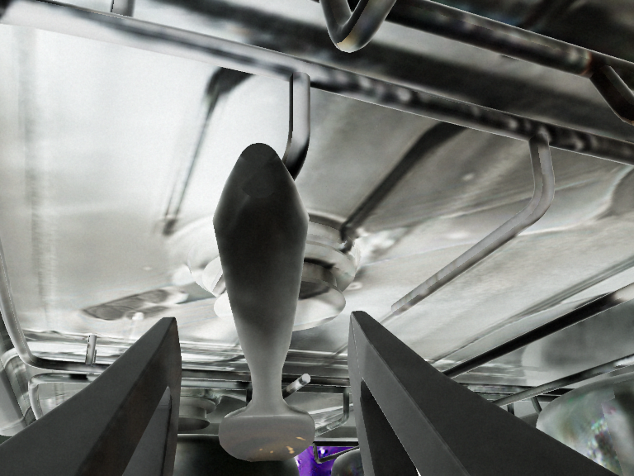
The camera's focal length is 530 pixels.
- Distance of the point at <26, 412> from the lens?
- 0.418 m
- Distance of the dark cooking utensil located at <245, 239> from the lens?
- 0.100 m
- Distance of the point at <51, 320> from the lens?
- 0.262 m
